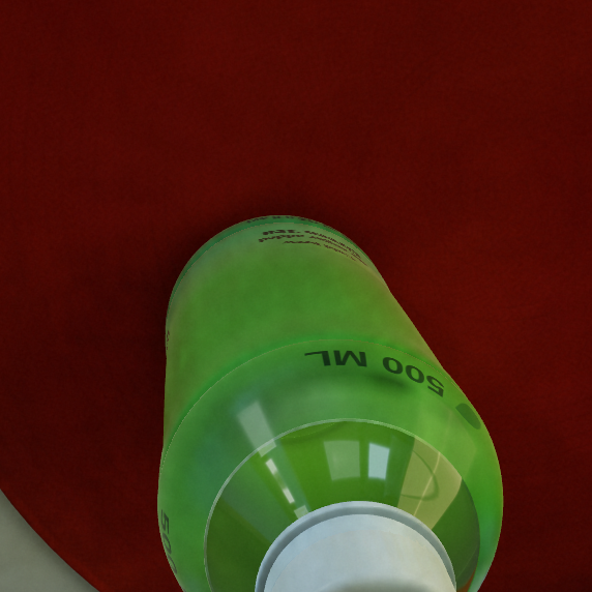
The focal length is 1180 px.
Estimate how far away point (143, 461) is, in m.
0.383
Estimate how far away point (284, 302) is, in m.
0.250
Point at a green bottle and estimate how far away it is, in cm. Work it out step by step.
Location: (261, 470)
Edge pixels: (159, 468), (458, 386)
Size in the image = √((458 − 159)² + (468 − 386)²) = 310 px
Actual size ≈ 5.7 cm
Depth = focal length × actual size / size in the image = 1180 × 5.7 / 310 = 21.7 cm
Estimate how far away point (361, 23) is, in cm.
34.2
